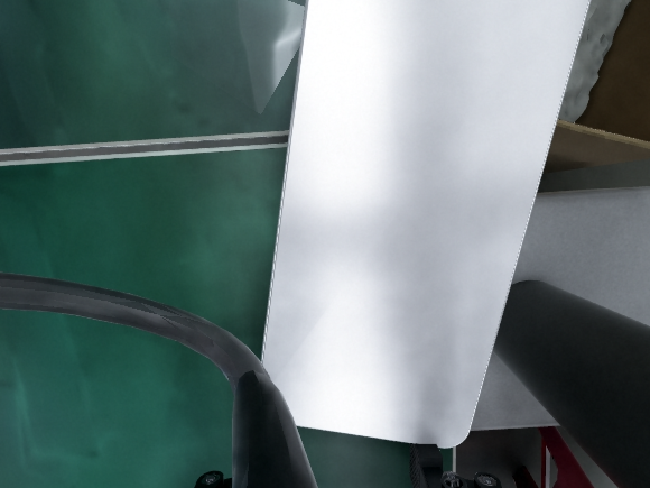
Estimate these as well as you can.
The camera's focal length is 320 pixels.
With depth held fixed, what translation aligns the gripper with the spot at pixel (195, 467) in cm? Answer in a sentence. -> Adjust 6.1 centimeters to the left and 0.7 centimeters down.
The spot at pixel (56, 453) on the left side of the tool? -> yes
How far should the hand move laterally to line up with the spot at pixel (139, 481) in cm? Reply in plain English. -> Roughly 8.4 centimeters to the left for the spot at pixel (139, 481).
From the wrist camera's point of view, how high or low is the spot at pixel (139, 481) relative to the gripper's aim in cm? Answer in a sentence. -> That's 1.4 centimeters down, gripper frame.
